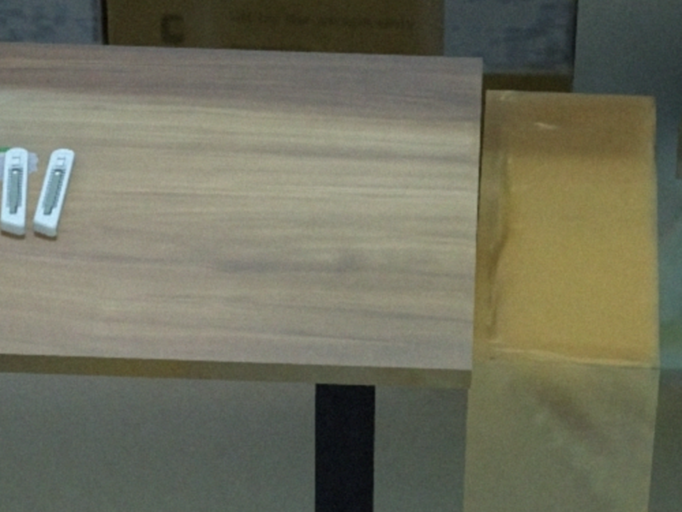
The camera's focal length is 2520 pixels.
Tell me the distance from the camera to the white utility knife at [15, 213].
223 cm.
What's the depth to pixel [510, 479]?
214 cm.
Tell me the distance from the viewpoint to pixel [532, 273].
221 cm.
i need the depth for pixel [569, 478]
213 cm.
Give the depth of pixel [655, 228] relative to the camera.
229 cm.
